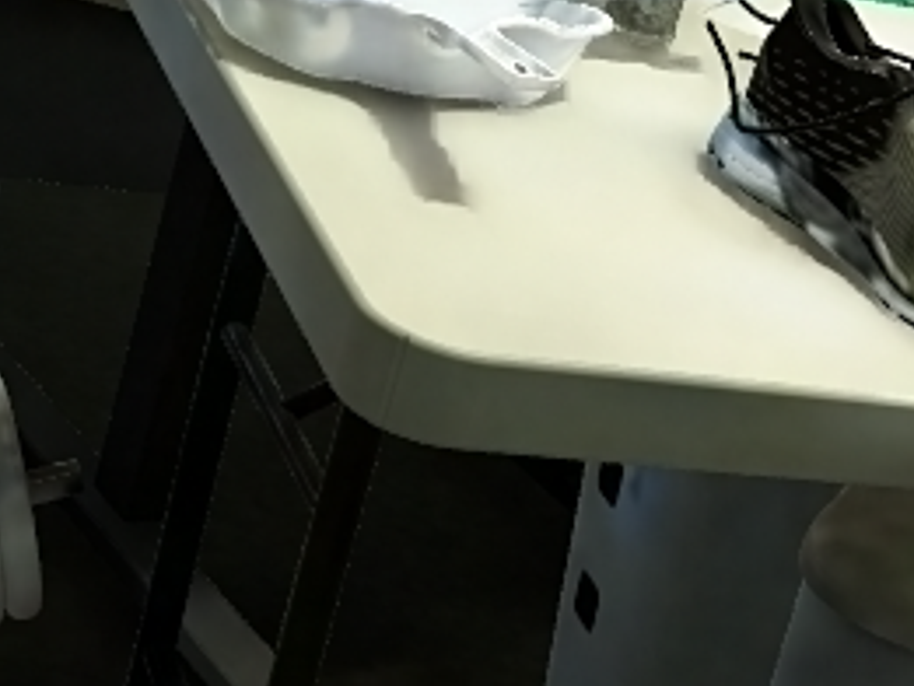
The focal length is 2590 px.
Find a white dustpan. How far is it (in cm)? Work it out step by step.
Location: (264, 1)
Edge pixels: (206, 1), (573, 61)
Size in pixels = √((573 - 206)² + (61 - 1)²) = 372 px
True size ≈ 20.9 cm
Depth = focal length · true size / size in pixels = 2590 · 20.9 / 372 = 145.5 cm
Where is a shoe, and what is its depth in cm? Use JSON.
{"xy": [814, 155], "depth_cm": 138.5}
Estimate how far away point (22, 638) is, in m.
2.382
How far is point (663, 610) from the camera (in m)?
1.879
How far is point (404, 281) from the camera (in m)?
1.189
